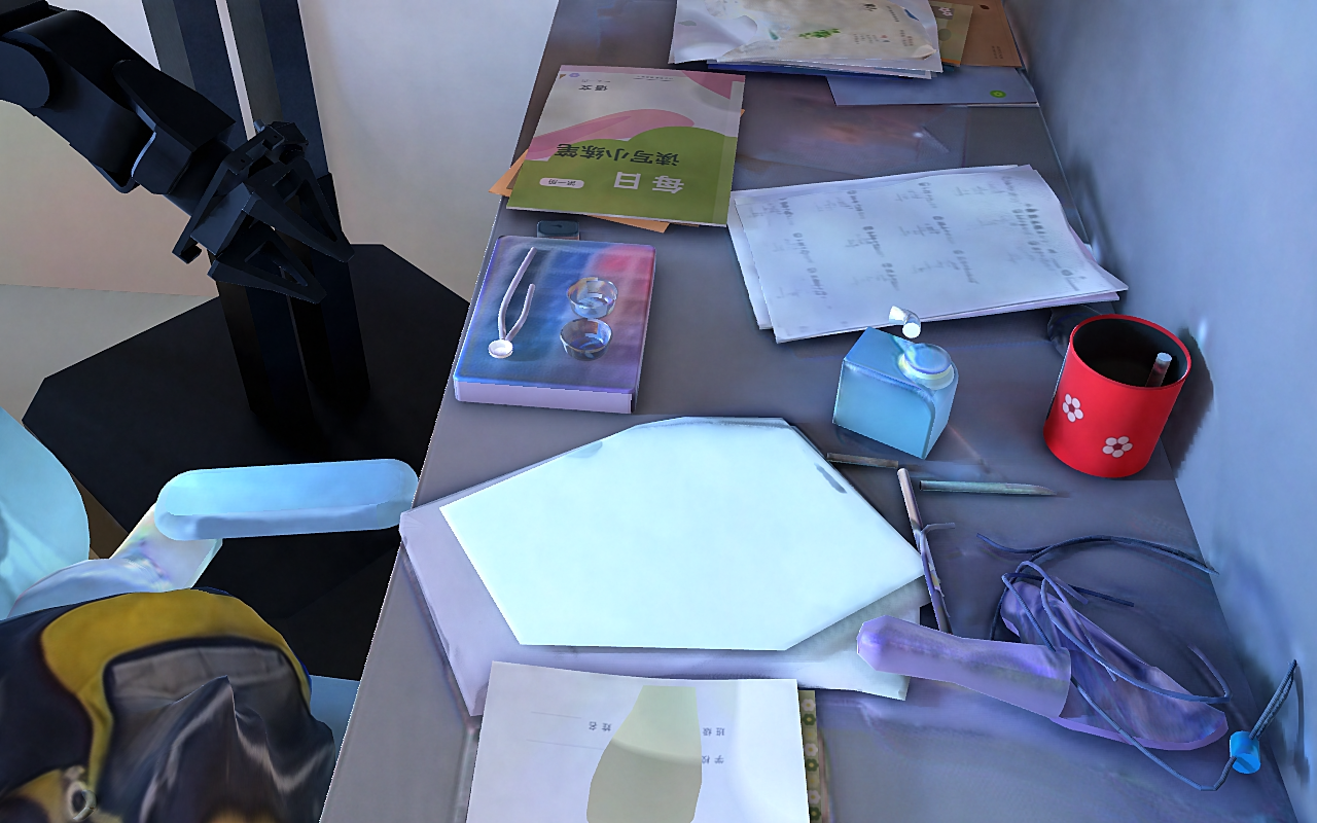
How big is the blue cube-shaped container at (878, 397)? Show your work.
Real size: about 8.9 cm
Edge pixels: (839, 377), (950, 408)
Apparent size = sqrt((950 - 839)^2 + (408 - 377)^2) = 115 px
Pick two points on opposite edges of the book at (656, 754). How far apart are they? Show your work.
Real size: about 5.7 cm
Edge pixels: (602, 754), (701, 754)
Apparent size = 701 - 602 = 99 px
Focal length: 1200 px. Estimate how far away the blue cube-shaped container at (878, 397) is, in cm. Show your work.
Depth = focal length * real size / apparent size = 1200 * 8.9 / 115 = 92.9 cm
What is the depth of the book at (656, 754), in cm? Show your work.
Depth = focal length * real size / apparent size = 1200 * 5.7 / 99 = 69.1 cm
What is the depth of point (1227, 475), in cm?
80.6
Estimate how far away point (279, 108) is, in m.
1.37
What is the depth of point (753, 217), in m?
1.12
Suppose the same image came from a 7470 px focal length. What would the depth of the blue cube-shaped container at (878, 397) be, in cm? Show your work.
Depth = focal length * real size / apparent size = 7470 * 8.9 / 115 = 578.1 cm
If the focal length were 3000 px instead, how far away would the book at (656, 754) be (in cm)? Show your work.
Depth = focal length * real size / apparent size = 3000 * 5.7 / 99 = 172.7 cm
